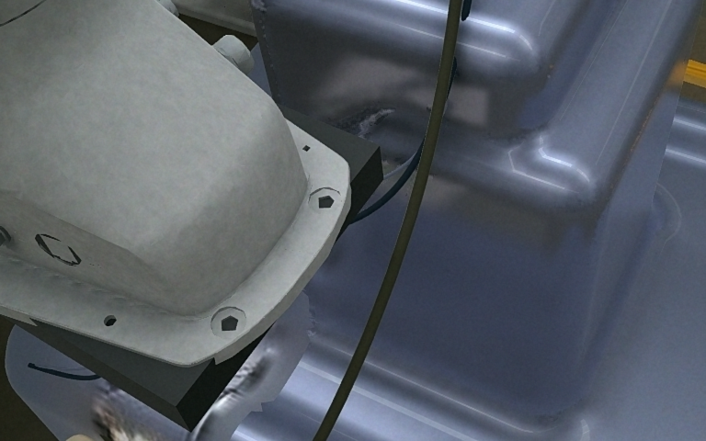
(1) Which object lies further away from the lens, the spot at pixel <274, 318> or the spot at pixel <490, 140>?
Solution: I think the spot at pixel <490, 140>.
(2) Which object lies further away from the lens, the spot at pixel <373, 343> or the spot at pixel <214, 362>?
Solution: I think the spot at pixel <373, 343>.
(3) Which object lies further away from the lens, the spot at pixel <506, 121> or the spot at pixel <609, 350>?
Solution: I think the spot at pixel <609, 350>.
(4) Can you tell how far the spot at pixel <469, 122> is from the camera? I need it in inches.
Solution: Approximately 22.0 inches.
(5) From the spot at pixel <274, 318>, how far is the spot at pixel <490, 140>? I need it in inches.
Solution: ~8.0 inches
(6) Can you estimate how far the spot at pixel <469, 122> is from the spot at pixel <373, 343>? I need it in inches.
Solution: Approximately 12.3 inches.
